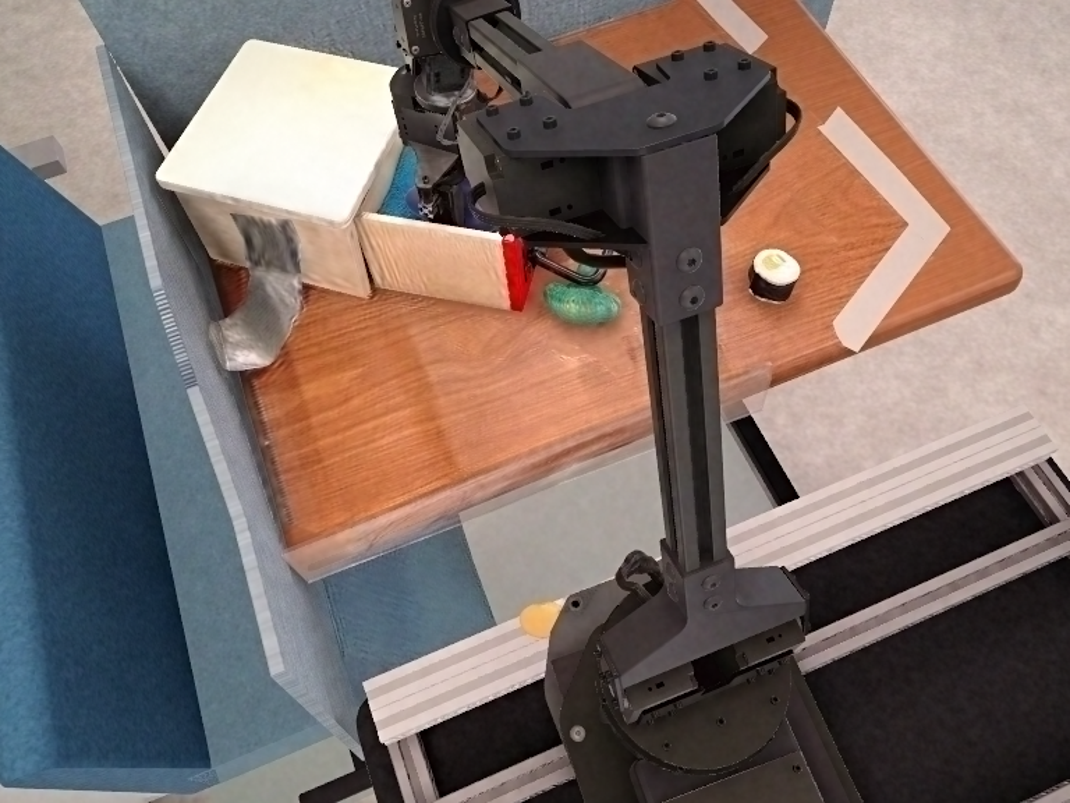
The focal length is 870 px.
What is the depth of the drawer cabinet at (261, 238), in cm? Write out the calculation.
True span ≈ 25.2 cm
Opposite edges: (237, 370), (297, 47)
Apparent span = √((297 − 237)² + (370 − 47)²) = 329 px
Distance from the camera = focal length × true span ÷ apparent span = 870 × 25.2 ÷ 329 = 66.6 cm
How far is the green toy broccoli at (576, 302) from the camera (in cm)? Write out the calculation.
True span ≈ 5.6 cm
Opposite edges: (546, 301), (621, 305)
Apparent span = √((621 − 546)² + (305 − 301)²) = 75 px
Distance from the camera = focal length × true span ÷ apparent span = 870 × 5.6 ÷ 75 = 65.0 cm
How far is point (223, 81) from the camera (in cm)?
65.6
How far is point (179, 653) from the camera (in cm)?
73.7
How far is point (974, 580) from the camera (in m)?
0.560
